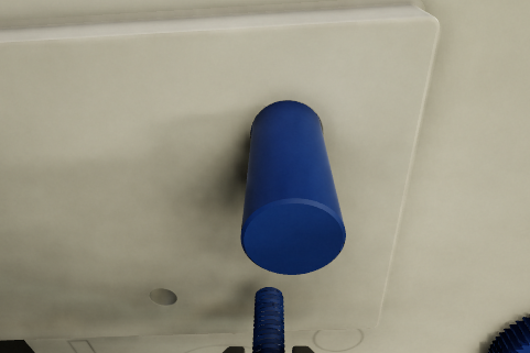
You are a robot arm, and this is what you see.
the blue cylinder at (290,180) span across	1.5 centimeters.
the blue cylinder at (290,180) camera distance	5.5 centimeters.
